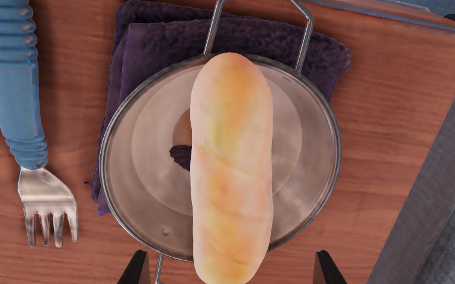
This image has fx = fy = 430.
Relative to where the hand is now, is the fork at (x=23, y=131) left or right?
left

how far forward along the approach axis is the fork relative to the finger tips
In cm, please. Digits only.
7.8

The point at (x=283, y=155) or the yellow elongated food: which one is nearer the fingertips?
yellow elongated food

Fingertips: closer than 3 cm to the point at (x=226, y=271)? (Y/N)
N

What lateral correction lines the TCP up with the point at (x=214, y=193)? In cm, please. Digits only. Count right as positive.
-0.6

Measured only along the gripper's pointing direction, how far away from the fingertips is the point at (x=214, y=193)? In cm, please. Digits only.
4.4

